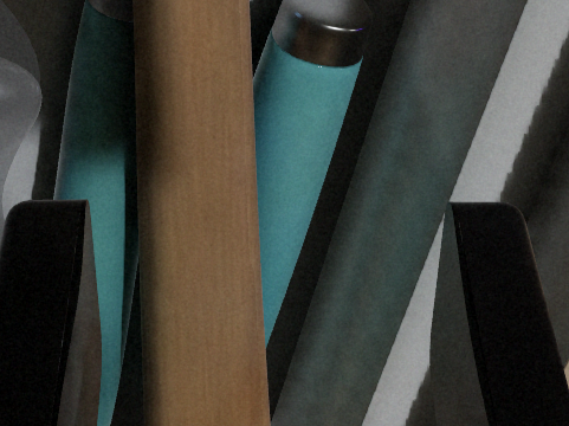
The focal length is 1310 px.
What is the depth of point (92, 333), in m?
0.12
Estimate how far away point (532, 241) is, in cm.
23.4
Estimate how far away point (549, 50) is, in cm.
21.4
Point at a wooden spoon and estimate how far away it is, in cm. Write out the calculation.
Location: (198, 355)
Edges: (137, 210), (257, 205)
Apparent span = sqrt((257 - 137)^2 + (210 - 205)^2) = 120 px
Real span: about 2.3 cm
Depth = focal length * real span / apparent span = 1310 * 2.3 / 120 = 25.1 cm
